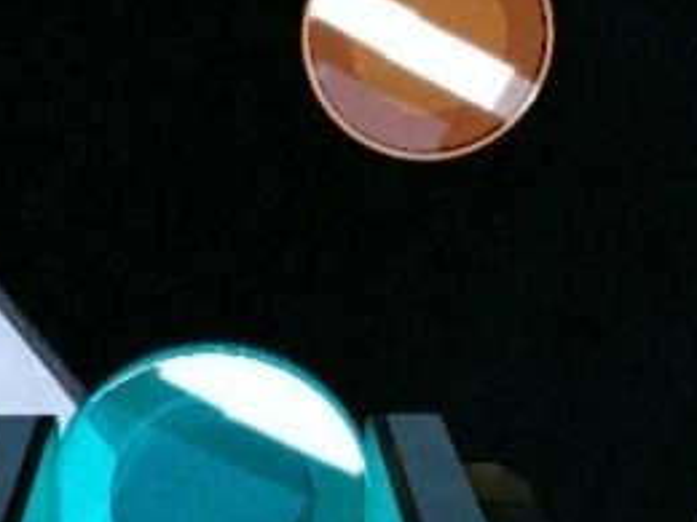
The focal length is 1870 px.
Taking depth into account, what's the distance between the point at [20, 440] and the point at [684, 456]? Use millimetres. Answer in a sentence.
The vector from the point at [20, 440] to the point at [684, 456] has a length of 111 mm.

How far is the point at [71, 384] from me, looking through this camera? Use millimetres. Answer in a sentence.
The camera is separated from the point at [71, 384] by 238 mm.

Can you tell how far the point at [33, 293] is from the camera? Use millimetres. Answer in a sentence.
Looking through the camera, the point at [33, 293] is about 238 mm away.

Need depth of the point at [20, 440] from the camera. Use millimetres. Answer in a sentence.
The camera depth at the point at [20, 440] is 167 mm.

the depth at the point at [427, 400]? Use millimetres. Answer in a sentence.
The camera is separated from the point at [427, 400] by 245 mm.

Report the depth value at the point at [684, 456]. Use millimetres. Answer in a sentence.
The point at [684, 456] lies at roughly 250 mm from the camera.

